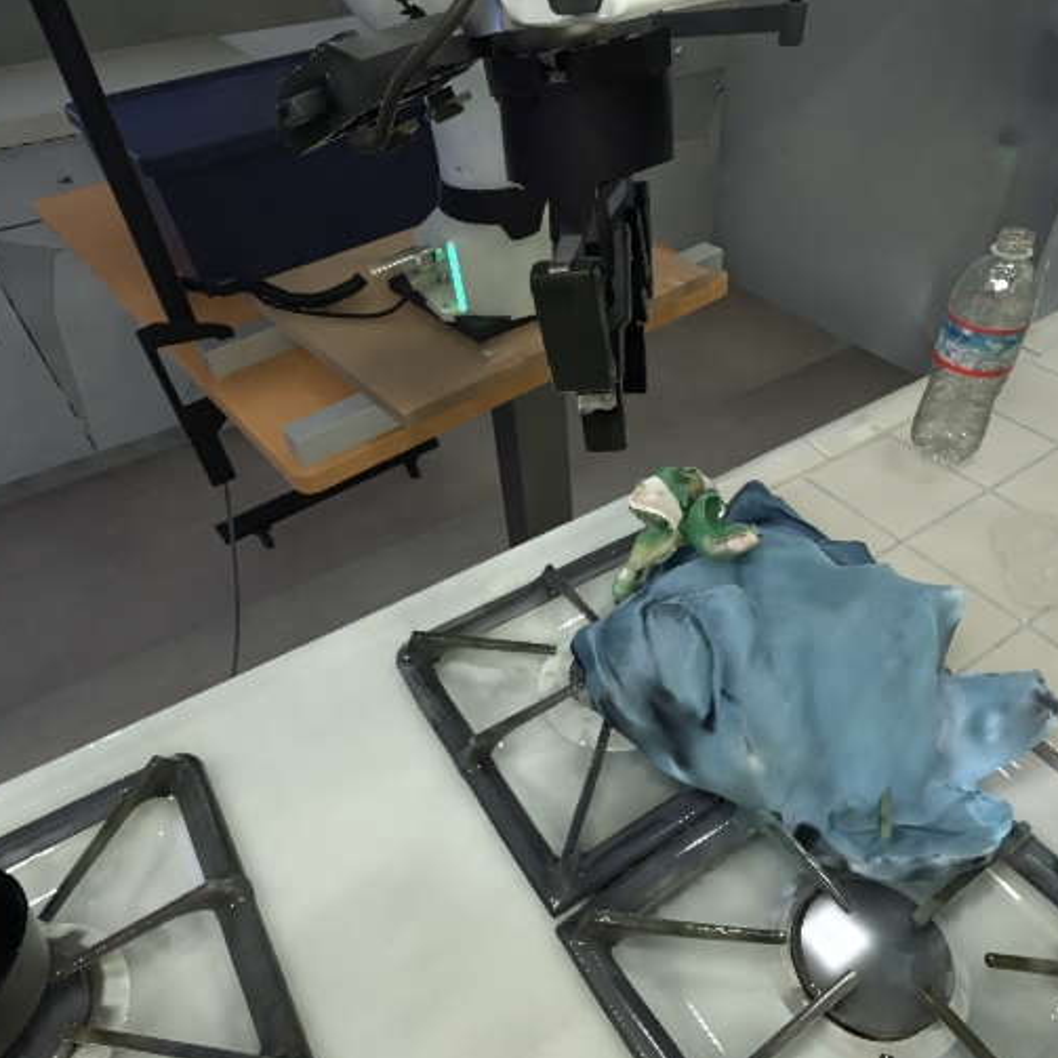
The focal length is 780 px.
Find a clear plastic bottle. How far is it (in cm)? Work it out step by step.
Position in the image: (945, 419)
Opposite edges: (940, 330), (1015, 360)
Span in pixels = sqrt((1015 - 940)^2 + (360 - 330)^2) = 81 px
True span: about 6.2 cm
Depth = focal length * true span / span in pixels = 780 * 6.2 / 81 = 59.7 cm
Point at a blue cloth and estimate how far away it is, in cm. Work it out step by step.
Position in the image: (735, 674)
Opposite edges: (644, 580), (980, 779)
Span in pixels = sqrt((980 - 644)^2 + (779 - 580)^2) = 391 px
True span: about 22.9 cm
Depth = focal length * true span / span in pixels = 780 * 22.9 / 391 = 45.7 cm
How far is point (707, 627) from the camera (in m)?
0.46
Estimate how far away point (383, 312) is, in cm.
95.1
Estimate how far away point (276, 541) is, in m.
2.06
